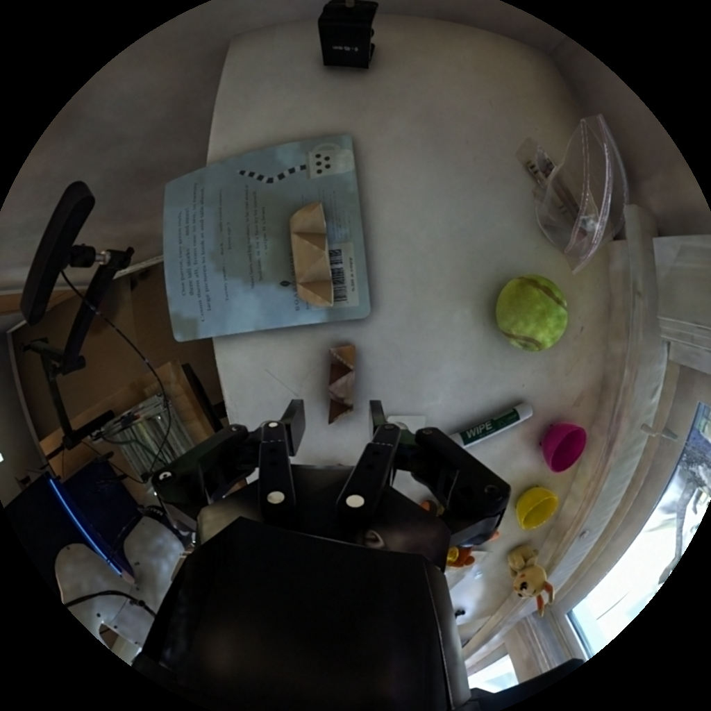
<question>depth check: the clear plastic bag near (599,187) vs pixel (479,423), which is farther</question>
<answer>pixel (479,423)</answer>
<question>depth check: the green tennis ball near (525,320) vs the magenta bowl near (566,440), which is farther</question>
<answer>the magenta bowl</answer>
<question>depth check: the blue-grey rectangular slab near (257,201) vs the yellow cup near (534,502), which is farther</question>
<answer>the yellow cup</answer>
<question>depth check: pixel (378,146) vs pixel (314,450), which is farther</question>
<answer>pixel (314,450)</answer>
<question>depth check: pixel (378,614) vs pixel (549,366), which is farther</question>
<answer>pixel (549,366)</answer>
